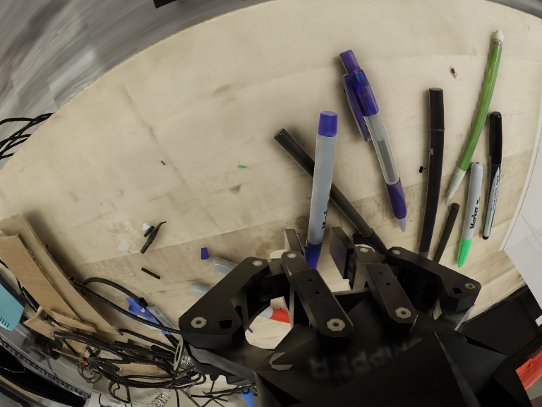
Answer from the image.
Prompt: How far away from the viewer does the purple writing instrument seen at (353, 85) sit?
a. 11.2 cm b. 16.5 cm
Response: a

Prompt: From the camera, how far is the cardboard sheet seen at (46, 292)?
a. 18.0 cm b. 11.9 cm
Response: a

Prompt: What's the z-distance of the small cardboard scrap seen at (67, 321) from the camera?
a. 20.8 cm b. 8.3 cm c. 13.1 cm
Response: a

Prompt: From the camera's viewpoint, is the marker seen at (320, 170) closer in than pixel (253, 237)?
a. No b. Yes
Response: b

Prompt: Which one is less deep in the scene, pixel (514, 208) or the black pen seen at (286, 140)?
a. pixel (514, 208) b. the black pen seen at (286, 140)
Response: b

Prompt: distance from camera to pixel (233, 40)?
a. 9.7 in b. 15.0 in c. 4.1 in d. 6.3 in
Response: c

